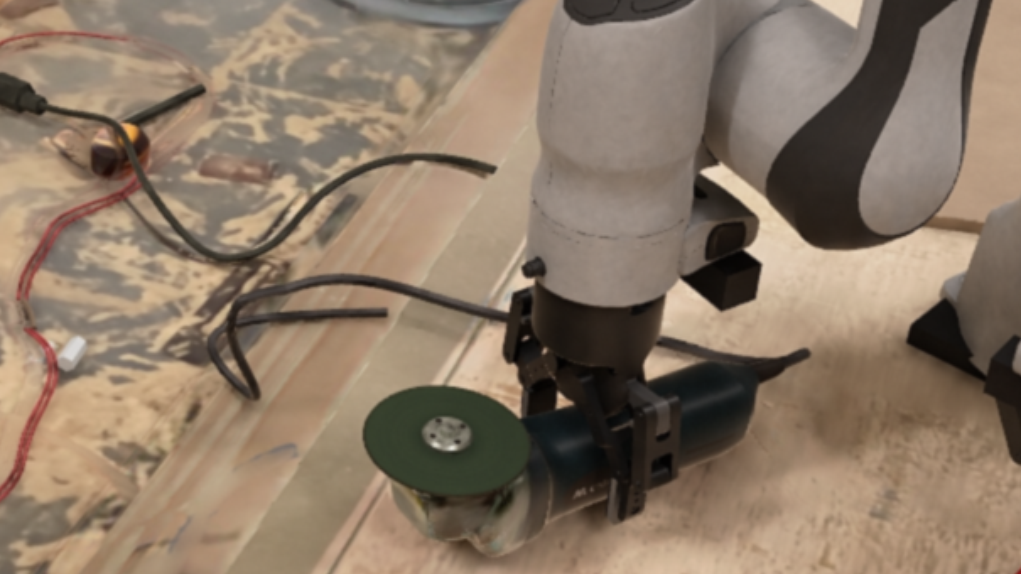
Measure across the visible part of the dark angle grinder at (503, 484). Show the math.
Actual span ≈ 10.4 cm
Opposite edges: (450, 386), (533, 538)
Span in pixels = √((533 − 450)² + (538 − 386)²) = 173 px
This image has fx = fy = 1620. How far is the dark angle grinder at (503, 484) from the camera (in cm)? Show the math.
Depth = focal length × actual span / span in pixels = 1620 × 10.4 / 173 = 97.4 cm
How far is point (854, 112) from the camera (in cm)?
77.3
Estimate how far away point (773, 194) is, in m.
0.823
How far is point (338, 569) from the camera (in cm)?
101.0
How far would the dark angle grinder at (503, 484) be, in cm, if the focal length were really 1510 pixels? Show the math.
Depth = focal length × actual span / span in pixels = 1510 × 10.4 / 173 = 90.8 cm
